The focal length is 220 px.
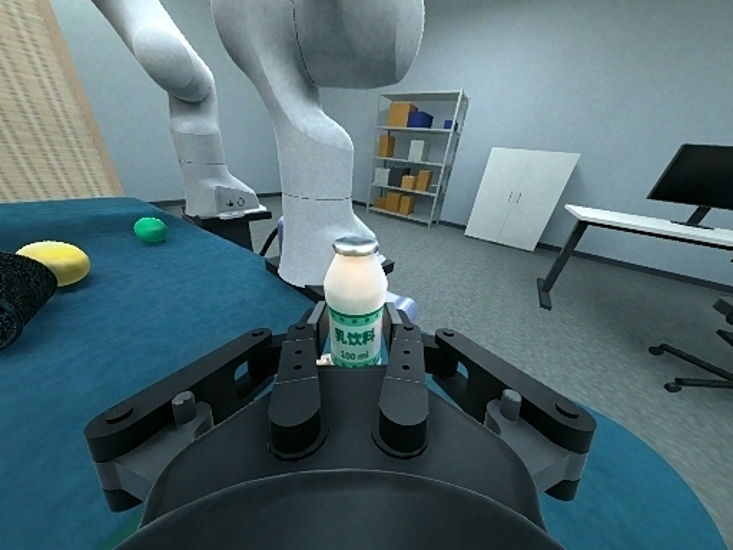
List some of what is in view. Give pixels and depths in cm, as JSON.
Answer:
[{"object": "green ball", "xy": [149, 229], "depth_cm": 46.9}]

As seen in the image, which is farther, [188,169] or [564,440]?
[188,169]

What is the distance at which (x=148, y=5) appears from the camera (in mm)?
440

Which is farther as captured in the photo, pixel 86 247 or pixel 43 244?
pixel 86 247

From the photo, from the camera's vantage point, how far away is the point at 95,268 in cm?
38.3

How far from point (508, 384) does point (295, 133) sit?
0.328m

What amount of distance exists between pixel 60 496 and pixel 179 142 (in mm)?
687

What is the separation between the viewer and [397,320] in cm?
12.2

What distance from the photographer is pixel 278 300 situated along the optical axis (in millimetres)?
357

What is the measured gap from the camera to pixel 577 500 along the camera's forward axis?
172 millimetres

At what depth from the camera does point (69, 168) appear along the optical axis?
91.2cm

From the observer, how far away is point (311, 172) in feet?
0.979

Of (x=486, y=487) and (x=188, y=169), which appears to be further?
(x=188, y=169)

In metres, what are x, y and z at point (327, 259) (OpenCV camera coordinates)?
(-0.063, -0.024, 0.354)

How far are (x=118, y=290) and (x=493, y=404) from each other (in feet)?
1.638

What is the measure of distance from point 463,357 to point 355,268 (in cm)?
6.3

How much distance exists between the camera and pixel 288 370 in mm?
70

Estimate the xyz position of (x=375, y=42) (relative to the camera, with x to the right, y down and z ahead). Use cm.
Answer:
(1.0, -24.4, 23.1)
